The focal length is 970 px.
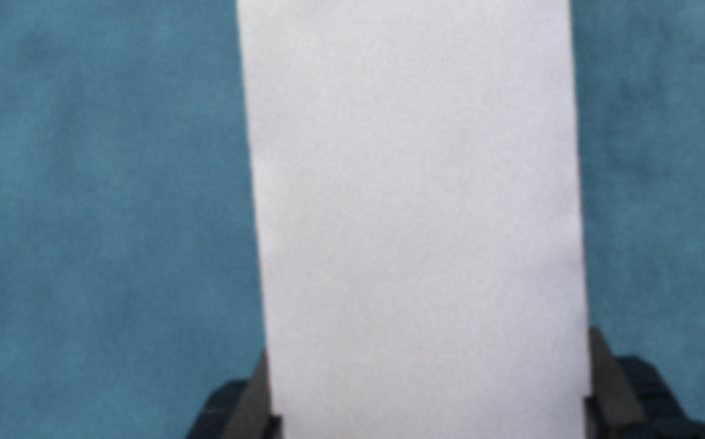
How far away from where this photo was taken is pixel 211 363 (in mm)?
232

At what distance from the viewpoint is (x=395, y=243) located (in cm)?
12.3

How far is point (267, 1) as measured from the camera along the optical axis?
120 millimetres

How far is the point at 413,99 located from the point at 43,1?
0.430 ft

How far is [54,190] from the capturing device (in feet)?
0.749

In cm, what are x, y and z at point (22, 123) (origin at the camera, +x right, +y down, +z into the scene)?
(-7.3, -2.2, 22.6)

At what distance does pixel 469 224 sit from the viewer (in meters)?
0.122

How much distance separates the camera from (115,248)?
22.9cm

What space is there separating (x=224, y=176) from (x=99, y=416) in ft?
0.204

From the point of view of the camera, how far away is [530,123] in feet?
0.392

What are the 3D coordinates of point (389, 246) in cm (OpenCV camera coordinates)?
(0.5, 0.3, 12.4)

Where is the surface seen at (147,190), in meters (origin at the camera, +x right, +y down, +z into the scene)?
(-0.046, -0.007, 0.226)

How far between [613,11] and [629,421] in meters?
0.120

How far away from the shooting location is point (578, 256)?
0.122 metres

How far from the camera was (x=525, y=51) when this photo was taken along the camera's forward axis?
0.118m
